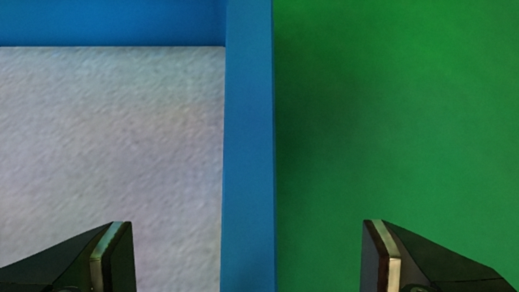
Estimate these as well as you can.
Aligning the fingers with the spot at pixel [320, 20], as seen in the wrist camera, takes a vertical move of seven centimetres up.
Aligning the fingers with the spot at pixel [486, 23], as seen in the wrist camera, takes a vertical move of seven centimetres up.
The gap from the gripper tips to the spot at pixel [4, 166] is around twenty-one centimetres.
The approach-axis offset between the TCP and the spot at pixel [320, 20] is twenty-two centimetres.
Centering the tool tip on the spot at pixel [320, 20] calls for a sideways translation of four centimetres to the right.
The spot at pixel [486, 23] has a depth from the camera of thirty-five centimetres.
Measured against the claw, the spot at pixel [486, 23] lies right.
